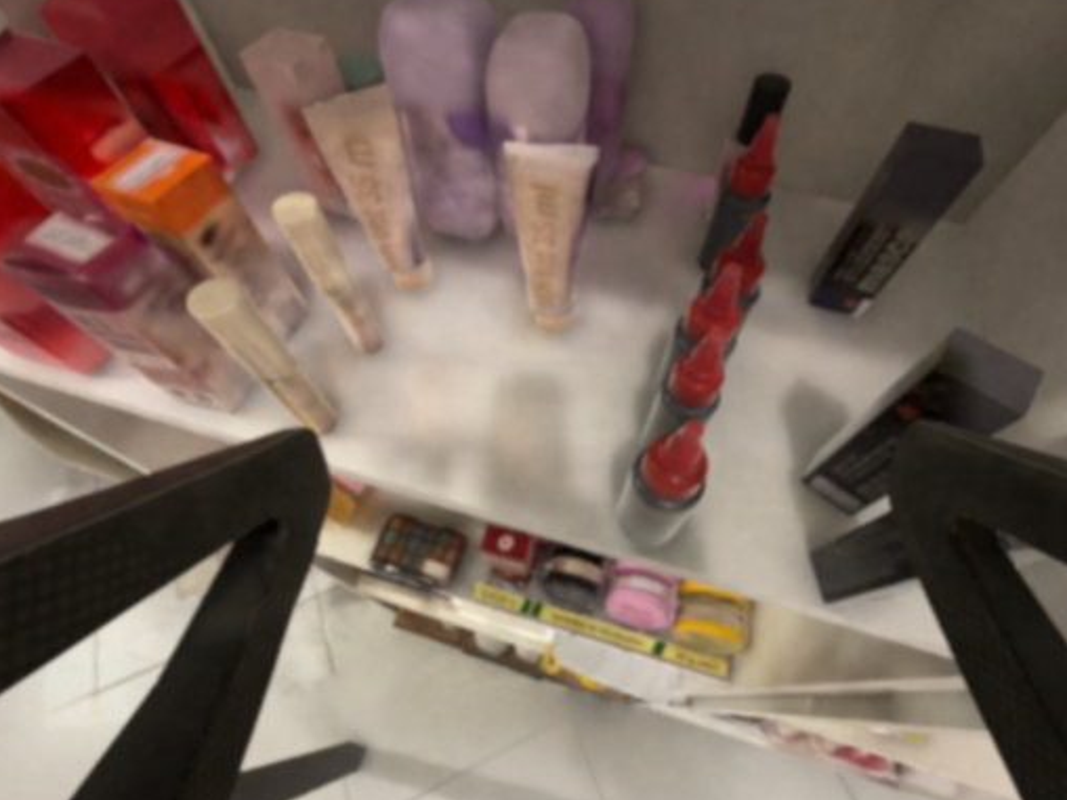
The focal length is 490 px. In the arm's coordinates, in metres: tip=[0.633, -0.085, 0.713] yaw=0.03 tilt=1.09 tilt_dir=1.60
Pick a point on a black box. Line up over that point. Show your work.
Black box: pixel (990, 376)
Going straight down, the gripper lands at: (560, 659)
Gap right in the picture ≈ 0.135 m
Gap up in the picture ≈ 0.056 m
Picture right, in the arm's axes = (cos(yaw), sin(yaw)) = (cos(0.03), sin(0.03)) = (1.000, 0.030)
Picture up, in the arm's axes = (-sin(yaw), cos(yaw)) = (-0.030, 1.000)
Move = gap right × picture right + gap up × picture up = 0.135 × (1.000, 0.030) + 0.056 × (-0.030, 1.000) = (0.133, 0.060) m
Goal = tip + move = (0.633, -0.085) + (0.133, 0.060) = (0.766, -0.025) m
Distance to move = √(0.133² + 0.060²) = 0.146 m
Lined up before the move (within 0.02 m)? 0.146 ≥ 0.02, so no
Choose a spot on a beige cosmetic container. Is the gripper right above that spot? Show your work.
Beige cosmetic container: pixel (538, 202)
Going straight down, the gripper lands at: (560, 659)
Gap right in the picture ≈ -0.018 m
Gap up in the picture ≈ 0.158 m
Picture right, in the arm's axes = (cos(yaw), sin(yaw)) = (cos(0.03), sin(0.03)) = (1.000, 0.030)
Picture up, in the arm's axes = (-sin(yaw), cos(yaw)) = (-0.030, 1.000)
Move = gap right × picture right + gap up × picture up = -0.018 × (1.000, 0.030) + 0.158 × (-0.030, 1.000) = (-0.023, 0.157) m
Goal = tip + move = (0.633, -0.085) + (-0.023, 0.157) = (0.610, 0.072) m
Distance to move = √((-0.023)² + 0.157²) = 0.159 m
Lined up (within 0.02 m)? 0.159 ≥ 0.02, so no
